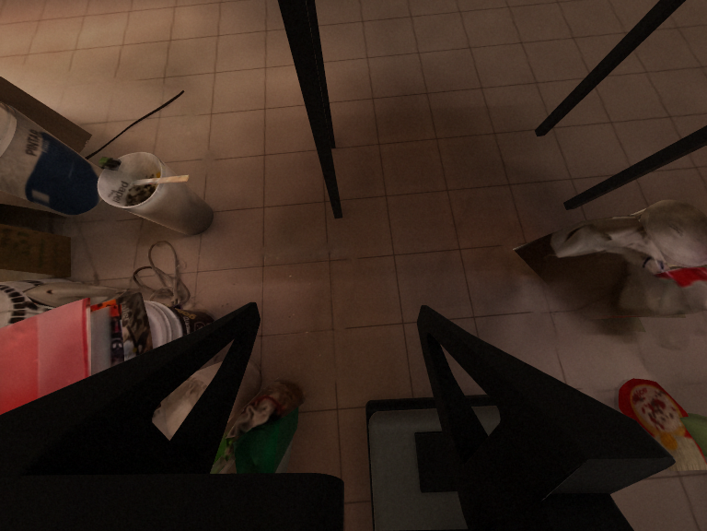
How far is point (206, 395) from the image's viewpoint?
3.42 inches

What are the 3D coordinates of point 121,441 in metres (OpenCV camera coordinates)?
(-0.053, 0.040, 0.048)

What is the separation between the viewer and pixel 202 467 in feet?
0.25

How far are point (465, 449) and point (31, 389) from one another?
2.989ft

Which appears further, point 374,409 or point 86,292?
point 86,292

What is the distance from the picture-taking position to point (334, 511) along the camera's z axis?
0.03m

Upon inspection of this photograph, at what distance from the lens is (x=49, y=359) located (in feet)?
1.62

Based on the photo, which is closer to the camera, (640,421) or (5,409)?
(5,409)

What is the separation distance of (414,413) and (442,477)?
0.16 metres

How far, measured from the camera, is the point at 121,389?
0.160ft

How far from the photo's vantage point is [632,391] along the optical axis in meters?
0.78

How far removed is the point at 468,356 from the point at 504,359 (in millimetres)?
11

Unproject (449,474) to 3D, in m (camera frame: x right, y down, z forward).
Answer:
(0.280, 0.607, 0.604)

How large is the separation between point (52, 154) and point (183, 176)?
741 millimetres

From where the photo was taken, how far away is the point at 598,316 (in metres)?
0.83

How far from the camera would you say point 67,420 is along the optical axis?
41 millimetres

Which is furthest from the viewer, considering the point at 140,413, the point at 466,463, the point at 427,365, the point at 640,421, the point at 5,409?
the point at 640,421
